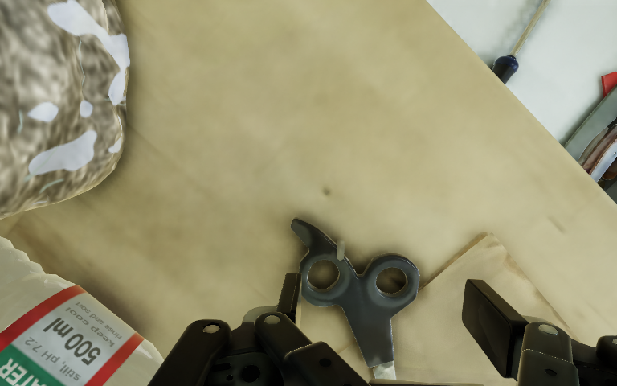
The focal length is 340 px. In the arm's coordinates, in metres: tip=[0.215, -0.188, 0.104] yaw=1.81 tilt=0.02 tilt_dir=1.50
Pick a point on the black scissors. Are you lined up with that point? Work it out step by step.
Black scissors: pixel (349, 289)
Where the gripper would land: (374, 279)
Offset right in the picture ~ -0.013 m
Offset up in the picture ~ -0.006 m
Picture right, in the arm's axes = (cos(yaw), sin(yaw)) = (cos(1.81), sin(1.81)) = (-0.237, 0.972)
Picture up, in the arm's axes = (-sin(yaw), cos(yaw)) = (-0.972, -0.237)
Move = offset right * picture right + offset up * picture up = -0.013 * (-0.237, 0.972) + (-0.006) * (-0.972, -0.237) = (0.009, -0.011) m
Goal = tip + move = (0.215, -0.188) + (0.009, -0.011) = (0.224, -0.199) m
Distance to move = sqrt(0.009**2 + (-0.011)**2) = 0.014 m
Lined up (within 0.02 m)? 0.014 < 0.02, so yes
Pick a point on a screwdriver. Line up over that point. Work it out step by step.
Screwdriver: pixel (504, 72)
Where the gripper would land: (374, 279)
Offset right in the picture ~ 0.146 m
Offset up in the picture ~ 0.128 m
Picture right, in the arm's axes = (cos(yaw), sin(yaw)) = (cos(1.81), sin(1.81)) = (-0.237, 0.972)
Picture up, in the arm's axes = (-sin(yaw), cos(yaw)) = (-0.972, -0.237)
Move = offset right * picture right + offset up * picture up = 0.146 * (-0.237, 0.972) + 0.128 * (-0.972, -0.237) = (-0.159, 0.112) m
Goal = tip + move = (0.215, -0.188) + (-0.159, 0.112) = (0.056, -0.076) m
Distance to move = sqrt((-0.159)**2 + 0.112**2) = 0.194 m
Already lined up (within 0.02 m)? 0.194 >= 0.02, so no
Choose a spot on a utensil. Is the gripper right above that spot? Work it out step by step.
Utensil: pixel (605, 130)
Where the gripper would land: (374, 279)
Offset right in the picture ~ 0.262 m
Offset up in the picture ~ 0.077 m
Picture right, in the arm's axes = (cos(yaw), sin(yaw)) = (cos(1.81), sin(1.81)) = (-0.237, 0.972)
Picture up, in the arm's axes = (-sin(yaw), cos(yaw)) = (-0.972, -0.237)
Move = offset right * picture right + offset up * picture up = 0.262 * (-0.237, 0.972) + 0.077 * (-0.972, -0.237) = (-0.137, 0.236) m
Goal = tip + move = (0.215, -0.188) + (-0.137, 0.236) = (0.078, 0.048) m
Distance to move = sqrt((-0.137)**2 + 0.236**2) = 0.273 m
Lined up (within 0.02 m)? 0.273 >= 0.02, so no
